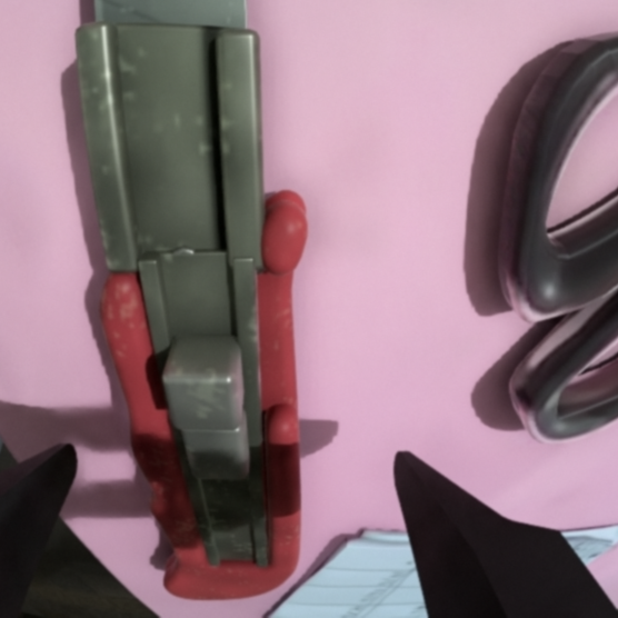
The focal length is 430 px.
**In the wrist camera's image, what's the vertical gap between the spot at pixel (213,507) and the gripper's pointing direction?**
19 mm down.

**Quick one: depth of the spot at pixel (213,507)?**
Approximately 89 mm.

**Where does the spot at pixel (213,507) sit laterally compared with the fingertips?**
5 mm to the left.

